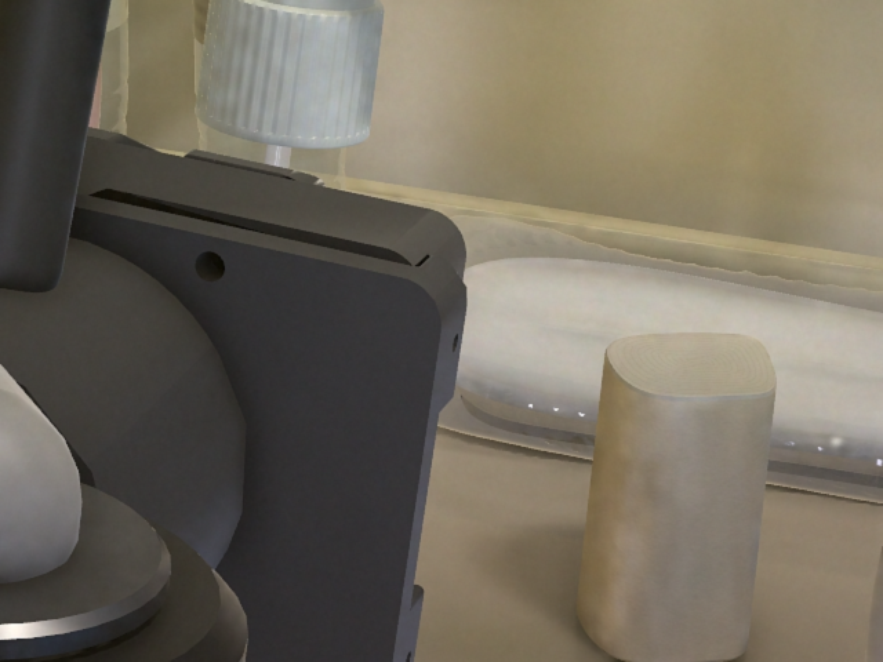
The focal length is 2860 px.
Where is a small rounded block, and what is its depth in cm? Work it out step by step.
Location: (711, 443)
Edges: (589, 487), (762, 506)
Apparent size = sqrt((762 - 589)^2 + (506 - 487)^2) = 174 px
Physical size: about 5.8 cm
Distance from the camera = focal length * physical size / apparent size = 2860 * 5.8 / 174 = 95.3 cm
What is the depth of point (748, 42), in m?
1.09
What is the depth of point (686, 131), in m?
1.12
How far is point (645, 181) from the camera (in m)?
1.13
